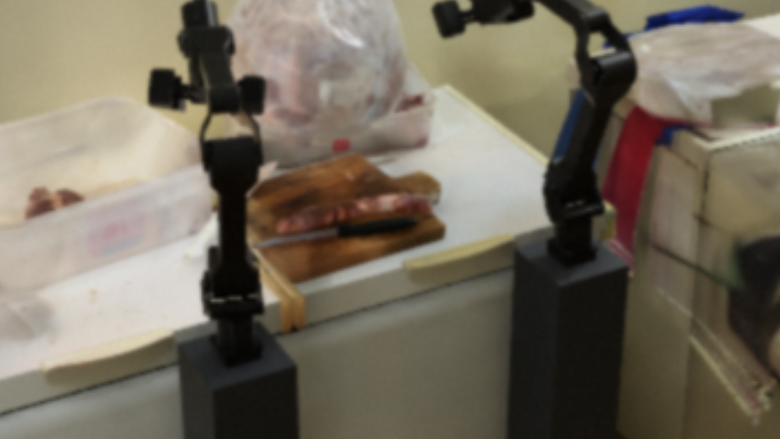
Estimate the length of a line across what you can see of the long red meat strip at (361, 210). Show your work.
Actual size ≈ 26.5 cm
Edge pixels: (279, 221), (429, 201)
Apparent size = √((429 - 279)² + (221 - 201)²) = 151 px
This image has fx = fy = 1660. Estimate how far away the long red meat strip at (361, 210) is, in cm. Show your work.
Distance = focal length × actual size / apparent size = 1660 × 26.5 / 151 = 291.3 cm
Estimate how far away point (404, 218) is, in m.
2.82
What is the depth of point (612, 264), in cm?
278.8
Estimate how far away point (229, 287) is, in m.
2.49
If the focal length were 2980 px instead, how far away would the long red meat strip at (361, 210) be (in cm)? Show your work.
Distance = focal length × actual size / apparent size = 2980 × 26.5 / 151 = 523.0 cm
